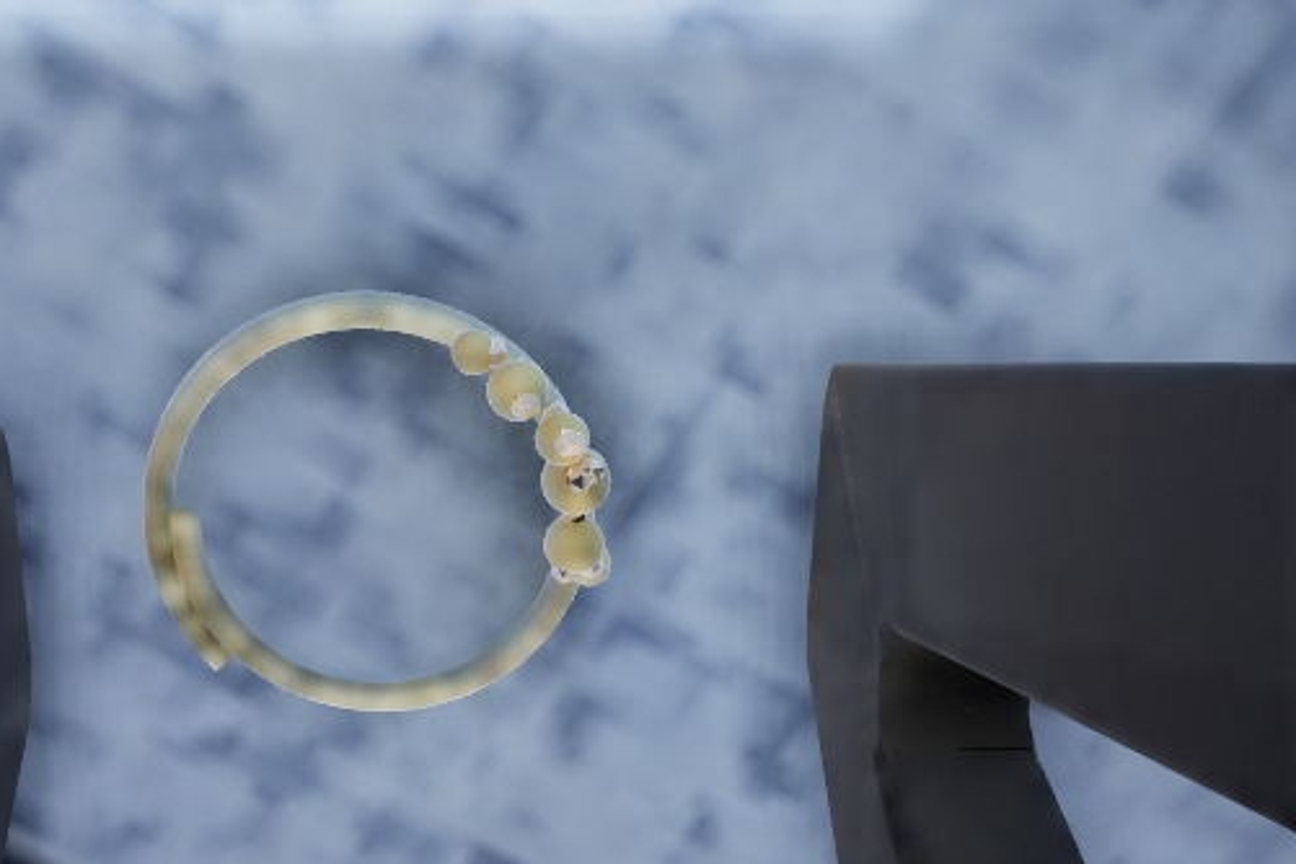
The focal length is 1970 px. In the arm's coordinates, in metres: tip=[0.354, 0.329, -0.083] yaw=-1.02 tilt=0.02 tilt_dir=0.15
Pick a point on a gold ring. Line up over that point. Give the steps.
Gold ring: pixel (182, 591)
Spot straight below the gripper: (416, 467)
Offset right in the image ≈ -0.011 m
Offset up in the image ≈ -0.007 m
Image right, in the arm's axes = (cos(yaw), sin(yaw)) = (cos(-1.02), sin(-1.02)) = (0.523, -0.852)
Image up, in the arm's axes = (-sin(yaw), cos(yaw)) = (0.852, 0.523)
Move = offset right × image right + offset up × image up = -0.011 × (0.523, -0.852) + (-0.007) × (0.852, 0.523) = (-0.012, 0.006) m
Goal = tip + move = (0.354, 0.329) + (-0.012, 0.006) = (0.342, 0.335) m
Length of the move = √((-0.012)² + 0.006²) = 0.013 m
Already lined up (within 0.02 m)? 0.013 < 0.02, so yes
